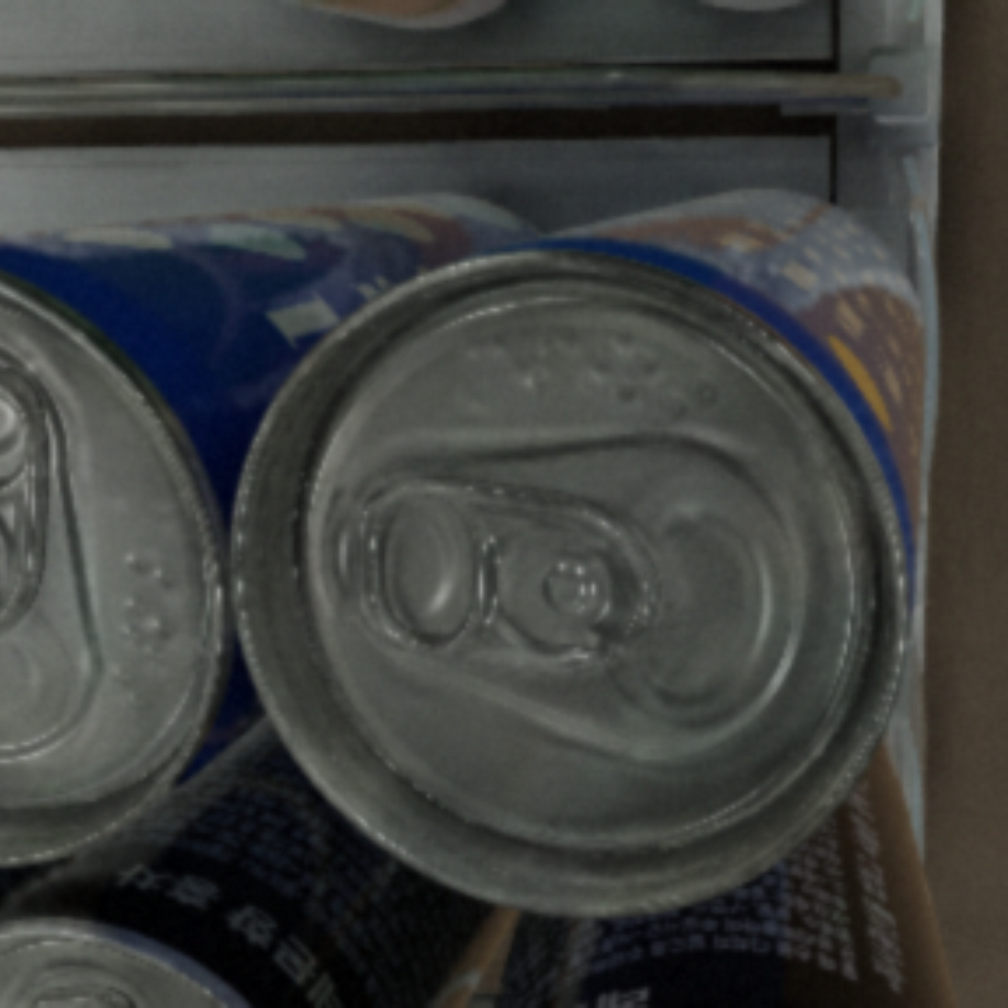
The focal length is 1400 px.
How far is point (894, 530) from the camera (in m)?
0.098
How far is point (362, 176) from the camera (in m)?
0.238
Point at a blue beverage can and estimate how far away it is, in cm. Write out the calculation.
Pixel: (579, 673)
Edges: (577, 228), (577, 916)
Span in the image = 916 - 228 = 688 px
Actual span ≈ 5.4 cm
Depth = focal length · actual span / span in the image = 1400 · 5.4 / 688 = 11.0 cm
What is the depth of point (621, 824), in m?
0.113
